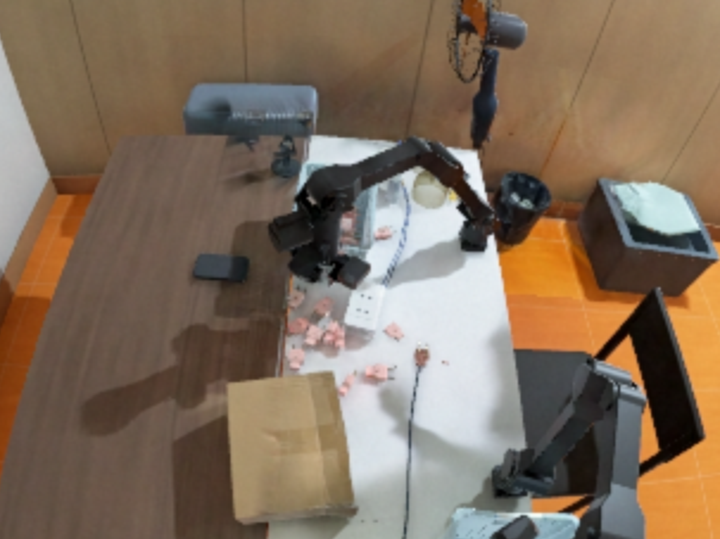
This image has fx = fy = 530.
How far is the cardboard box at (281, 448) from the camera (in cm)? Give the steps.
Real size ≈ 20.1 cm
Edges: (231, 452), (346, 443)
Size in pixels = √((346 - 231)² + (452 - 443)²) = 115 px
Distance = focal length · real size / size in pixels = 530 · 20.1 / 115 = 92.6 cm
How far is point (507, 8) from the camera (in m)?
1.557
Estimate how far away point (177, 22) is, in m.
1.598
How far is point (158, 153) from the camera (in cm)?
144.0
